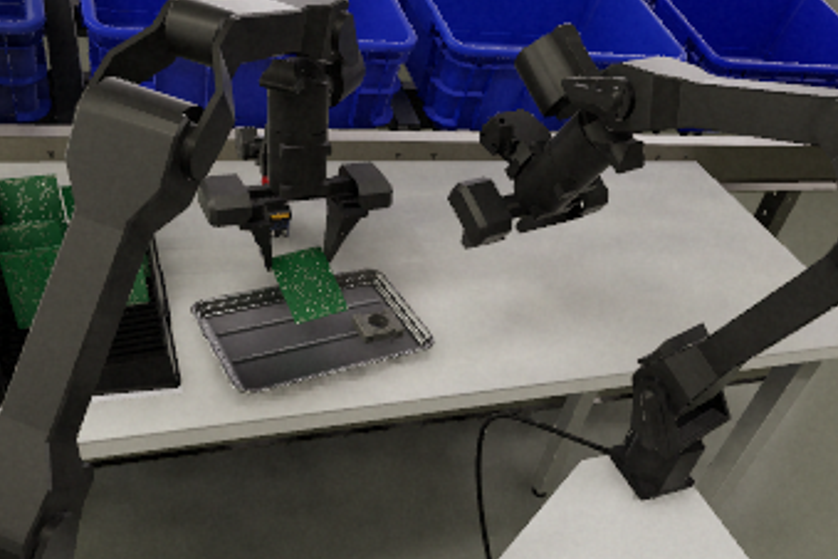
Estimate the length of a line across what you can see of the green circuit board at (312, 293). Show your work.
Physical size ≈ 7.7 cm
Edge pixels: (294, 252), (322, 316)
Apparent size = sqrt((322 - 294)^2 + (316 - 252)^2) = 70 px
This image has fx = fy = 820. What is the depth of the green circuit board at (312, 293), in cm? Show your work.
Depth = focal length * physical size / apparent size = 820 * 7.7 / 70 = 90.2 cm
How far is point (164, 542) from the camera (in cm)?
165.2
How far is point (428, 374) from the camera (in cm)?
89.4
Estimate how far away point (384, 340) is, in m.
0.915
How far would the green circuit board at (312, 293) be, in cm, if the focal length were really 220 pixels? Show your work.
Depth = focal length * physical size / apparent size = 220 * 7.7 / 70 = 24.2 cm
